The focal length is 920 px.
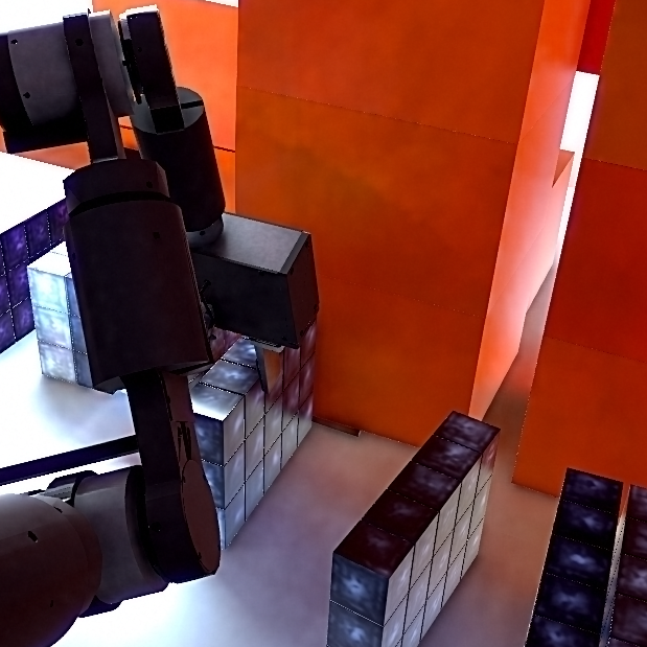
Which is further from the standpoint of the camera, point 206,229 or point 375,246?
point 375,246

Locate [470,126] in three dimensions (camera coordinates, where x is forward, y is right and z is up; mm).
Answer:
(751, 121, 161)

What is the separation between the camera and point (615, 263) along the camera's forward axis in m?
0.752

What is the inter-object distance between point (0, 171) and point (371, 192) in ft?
1.741

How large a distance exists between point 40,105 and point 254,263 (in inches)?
6.89

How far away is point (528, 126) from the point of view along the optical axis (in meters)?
0.760

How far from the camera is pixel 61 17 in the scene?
4.497 feet

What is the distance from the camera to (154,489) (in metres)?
0.484

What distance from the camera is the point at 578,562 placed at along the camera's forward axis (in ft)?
2.019

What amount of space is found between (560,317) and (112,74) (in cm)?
44.3

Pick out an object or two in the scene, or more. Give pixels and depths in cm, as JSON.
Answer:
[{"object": "pack", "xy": [560, 616], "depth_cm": 57.6}, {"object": "gridded slab", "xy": [382, 549], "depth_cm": 62.0}]

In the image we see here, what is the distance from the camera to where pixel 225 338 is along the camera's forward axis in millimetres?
977

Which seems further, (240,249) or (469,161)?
(469,161)

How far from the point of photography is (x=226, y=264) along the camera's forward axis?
0.642m

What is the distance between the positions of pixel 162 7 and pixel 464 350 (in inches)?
21.46

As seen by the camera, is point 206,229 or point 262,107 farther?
point 262,107

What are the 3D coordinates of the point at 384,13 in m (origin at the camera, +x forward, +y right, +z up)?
(0.737, 0.049, 0.248)

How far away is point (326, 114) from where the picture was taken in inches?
31.64
